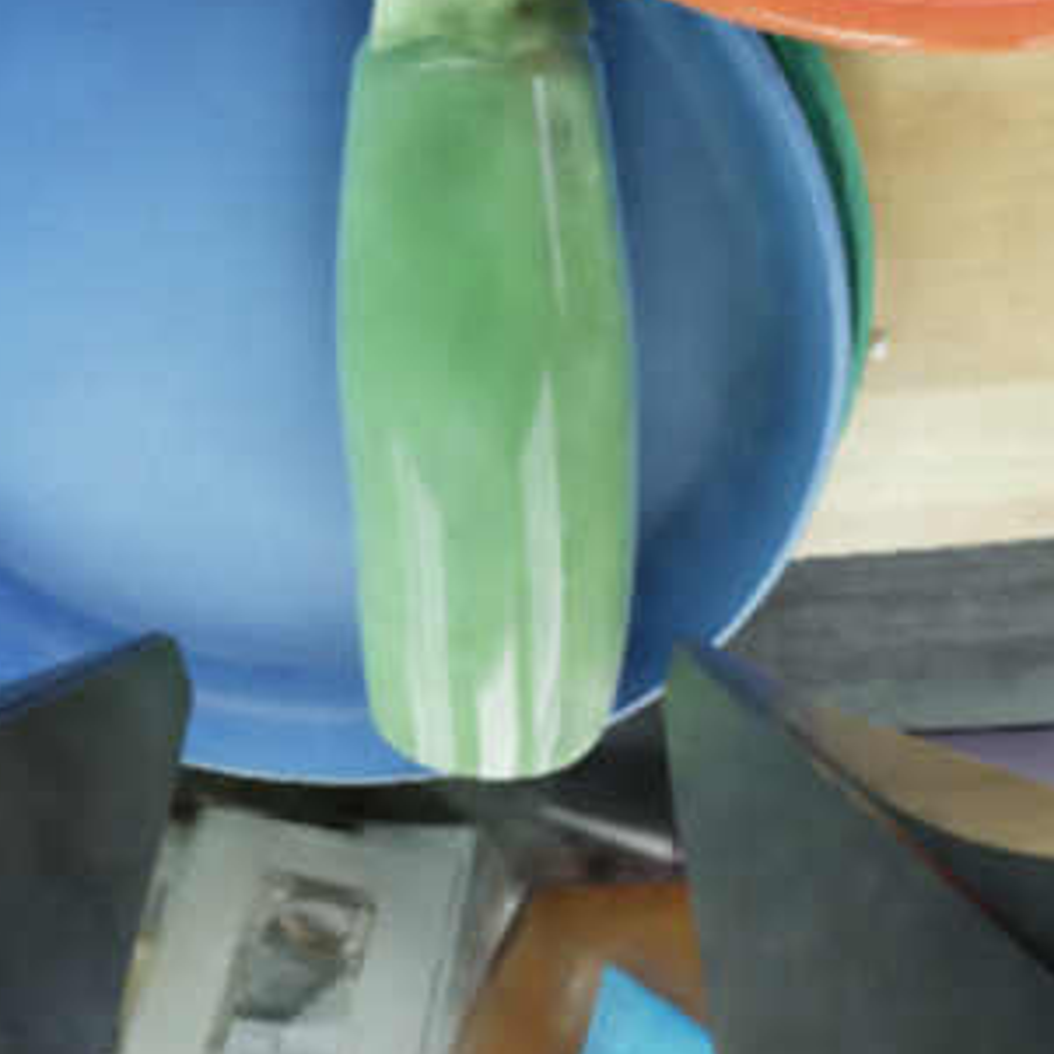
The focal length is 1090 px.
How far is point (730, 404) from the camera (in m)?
0.164
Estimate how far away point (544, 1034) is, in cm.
155.3
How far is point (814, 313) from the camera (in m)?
0.139
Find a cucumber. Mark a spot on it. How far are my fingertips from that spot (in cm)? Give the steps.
Where the fingertips would meet: at (422, 664), depth ≈ 12.2 cm
Cucumber: at (519, 138), depth ≈ 11.0 cm
Ahead = object depth - fingertip depth = 11.0 - 12.2 = -1.2 cm
Right of the fingertips ≈ 1.1 cm
Down from the fingertips ≈ -5.6 cm
Straight-line distance = √(ahead² + right² + down²) = √((-1.2)² + 1.1² + (-5.6)²) = 5.8 cm
